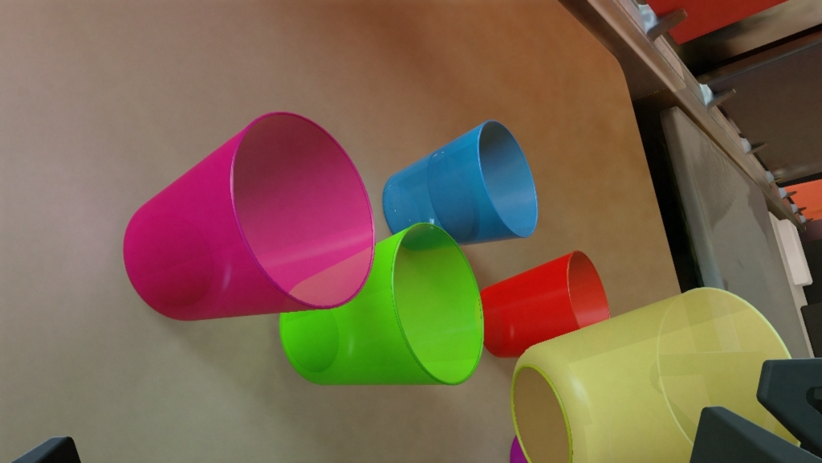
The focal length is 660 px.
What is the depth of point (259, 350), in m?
0.323
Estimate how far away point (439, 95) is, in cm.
55.7
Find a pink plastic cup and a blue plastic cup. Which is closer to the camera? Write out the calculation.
Pink plastic cup: at (290, 217), depth ≈ 30.0 cm
Blue plastic cup: at (478, 162), depth ≈ 38.5 cm
Comparison: 30.0 < 38.5
Closer: pink plastic cup
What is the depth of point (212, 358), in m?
0.299
